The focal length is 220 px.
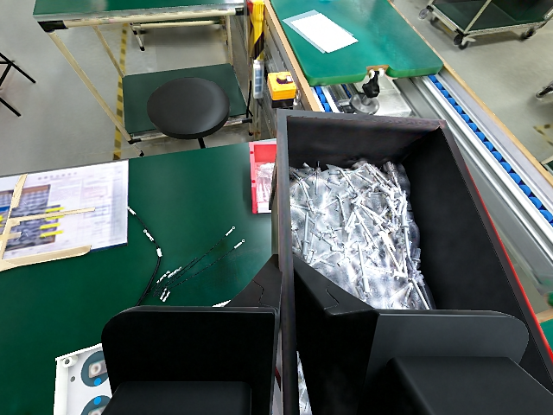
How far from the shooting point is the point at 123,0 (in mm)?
820

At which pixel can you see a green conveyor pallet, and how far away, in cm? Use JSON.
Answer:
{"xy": [378, 36], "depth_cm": 78.7}

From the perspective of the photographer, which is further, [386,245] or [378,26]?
[378,26]

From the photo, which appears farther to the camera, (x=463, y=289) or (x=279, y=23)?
(x=279, y=23)

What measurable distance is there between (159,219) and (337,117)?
45.2 cm

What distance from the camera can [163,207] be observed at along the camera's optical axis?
1.555 feet

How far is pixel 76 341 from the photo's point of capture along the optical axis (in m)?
0.357

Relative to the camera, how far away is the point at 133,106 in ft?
4.494

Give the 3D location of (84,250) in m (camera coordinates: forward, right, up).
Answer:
(0.416, -0.380, -0.085)

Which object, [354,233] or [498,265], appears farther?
[354,233]

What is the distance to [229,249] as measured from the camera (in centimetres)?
45.0

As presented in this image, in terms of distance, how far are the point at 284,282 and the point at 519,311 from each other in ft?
0.313

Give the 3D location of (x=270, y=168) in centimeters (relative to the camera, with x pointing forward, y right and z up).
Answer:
(53.6, -1.5, 9.7)

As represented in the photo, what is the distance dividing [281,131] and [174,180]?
0.462 meters

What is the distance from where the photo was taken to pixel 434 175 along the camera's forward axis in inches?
5.22

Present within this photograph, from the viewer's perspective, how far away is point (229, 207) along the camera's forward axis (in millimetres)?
490

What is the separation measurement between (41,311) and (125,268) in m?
0.144

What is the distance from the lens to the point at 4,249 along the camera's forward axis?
403 millimetres
